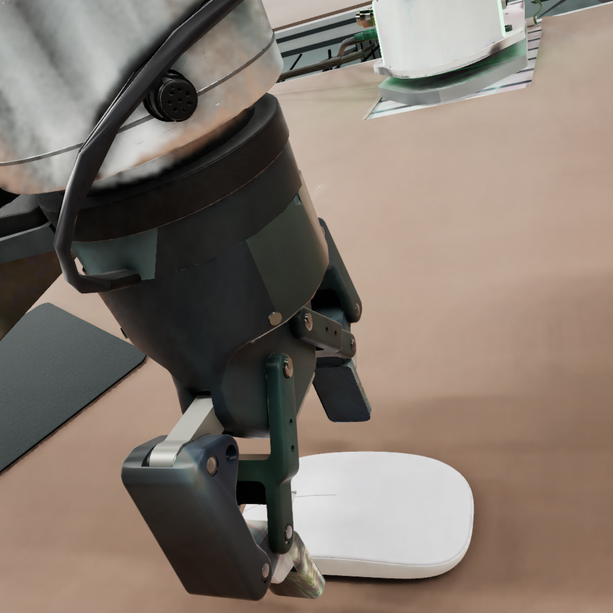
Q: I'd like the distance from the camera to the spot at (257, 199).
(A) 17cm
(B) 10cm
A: A
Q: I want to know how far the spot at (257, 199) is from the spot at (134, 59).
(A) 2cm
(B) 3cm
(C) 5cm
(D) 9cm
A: C
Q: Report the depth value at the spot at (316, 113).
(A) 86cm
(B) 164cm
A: A
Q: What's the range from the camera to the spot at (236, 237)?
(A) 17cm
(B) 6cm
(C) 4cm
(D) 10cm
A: A
